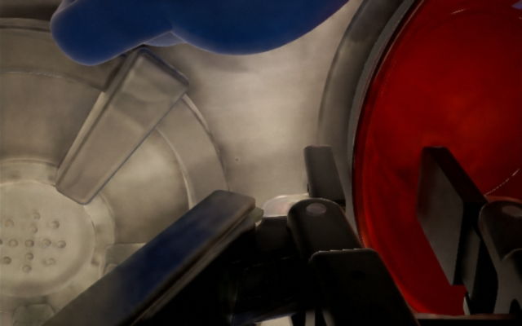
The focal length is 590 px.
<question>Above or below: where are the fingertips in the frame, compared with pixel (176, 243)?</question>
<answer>Above.</answer>
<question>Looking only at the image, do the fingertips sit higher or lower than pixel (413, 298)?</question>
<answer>Higher.</answer>
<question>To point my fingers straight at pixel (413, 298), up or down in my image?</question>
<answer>Down.</answer>
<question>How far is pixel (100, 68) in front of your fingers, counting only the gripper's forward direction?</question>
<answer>Around 1.5 centimetres.</answer>
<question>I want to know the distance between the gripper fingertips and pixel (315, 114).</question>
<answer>Around 4.4 centimetres.</answer>
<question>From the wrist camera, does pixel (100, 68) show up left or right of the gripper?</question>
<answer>Left.</answer>
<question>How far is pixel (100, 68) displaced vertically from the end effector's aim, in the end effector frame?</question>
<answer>2.8 centimetres up.</answer>
